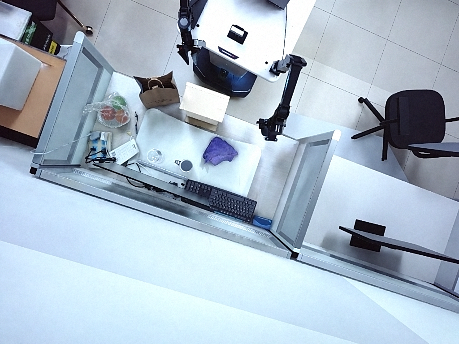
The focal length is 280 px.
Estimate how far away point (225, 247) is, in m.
1.17
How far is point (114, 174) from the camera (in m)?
1.67
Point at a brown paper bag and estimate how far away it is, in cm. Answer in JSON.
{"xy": [162, 89], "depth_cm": 141.8}
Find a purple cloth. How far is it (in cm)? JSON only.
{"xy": [219, 153], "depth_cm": 165.0}
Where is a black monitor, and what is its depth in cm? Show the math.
Location: (138, 178)
Endpoints: (95, 163), (209, 204)
Span in the image = sqrt((209 - 95)^2 + (204 - 163)^2) = 121 px
True span ≈ 54.3 cm
Depth = focal length * true span / span in the image = 280 * 54.3 / 121 = 125.7 cm
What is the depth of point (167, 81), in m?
1.60
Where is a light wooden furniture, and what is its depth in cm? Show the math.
Location: (209, 110)
Endpoints: (182, 100), (224, 114)
Span in the image = sqrt((224 - 182)^2 + (114 - 100)^2) = 44 px
True span ≈ 19.6 cm
Depth = focal length * true span / span in the image = 280 * 19.6 / 44 = 124.7 cm
